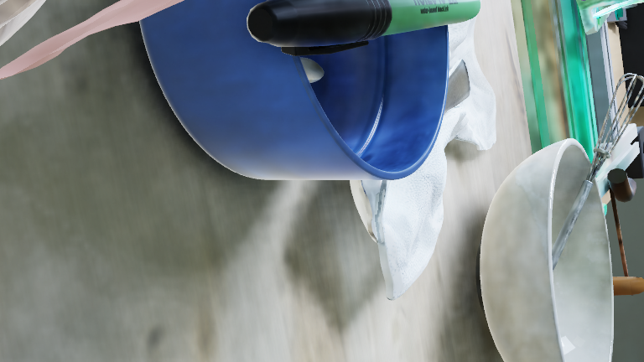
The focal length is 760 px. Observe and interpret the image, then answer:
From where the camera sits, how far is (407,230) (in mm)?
273

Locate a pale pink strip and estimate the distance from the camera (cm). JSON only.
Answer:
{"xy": [44, 50], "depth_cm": 12.5}

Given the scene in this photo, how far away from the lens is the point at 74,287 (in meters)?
0.175

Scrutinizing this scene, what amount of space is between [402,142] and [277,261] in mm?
55

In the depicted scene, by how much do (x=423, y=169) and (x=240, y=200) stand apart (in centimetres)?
8.5

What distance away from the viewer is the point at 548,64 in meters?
0.635

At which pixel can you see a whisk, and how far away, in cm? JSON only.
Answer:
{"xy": [576, 210], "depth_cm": 42.1}

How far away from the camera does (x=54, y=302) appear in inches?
6.68

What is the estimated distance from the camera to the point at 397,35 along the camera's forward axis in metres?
0.264

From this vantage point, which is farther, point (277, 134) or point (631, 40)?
point (631, 40)

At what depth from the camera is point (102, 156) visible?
0.186m

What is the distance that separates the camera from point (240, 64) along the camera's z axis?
18.0 centimetres

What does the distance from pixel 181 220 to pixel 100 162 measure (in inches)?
1.26

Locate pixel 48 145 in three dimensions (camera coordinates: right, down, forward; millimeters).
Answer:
(-62, -8, 172)

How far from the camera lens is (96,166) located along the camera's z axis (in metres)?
0.183

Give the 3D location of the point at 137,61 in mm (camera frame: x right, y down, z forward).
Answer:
(-48, -31, 199)

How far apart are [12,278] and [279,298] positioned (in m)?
0.101

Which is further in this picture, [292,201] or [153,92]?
[292,201]

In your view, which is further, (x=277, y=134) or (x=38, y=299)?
(x=277, y=134)
